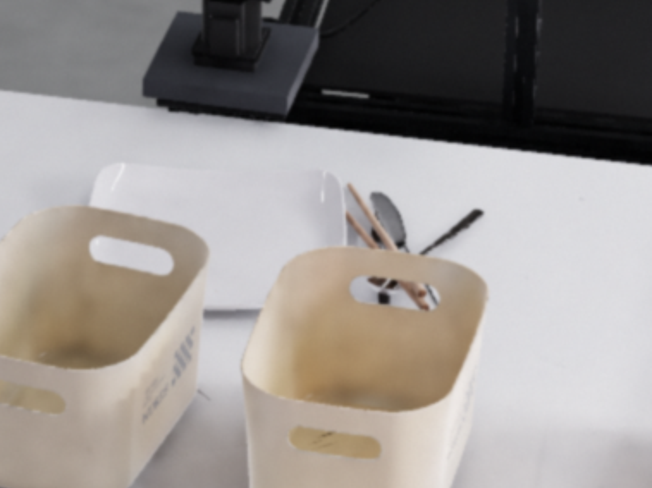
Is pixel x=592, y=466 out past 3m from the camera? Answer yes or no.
Yes.
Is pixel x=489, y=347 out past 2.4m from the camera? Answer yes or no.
Yes.
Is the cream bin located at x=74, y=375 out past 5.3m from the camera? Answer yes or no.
No.
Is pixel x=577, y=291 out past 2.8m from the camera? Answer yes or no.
Yes.
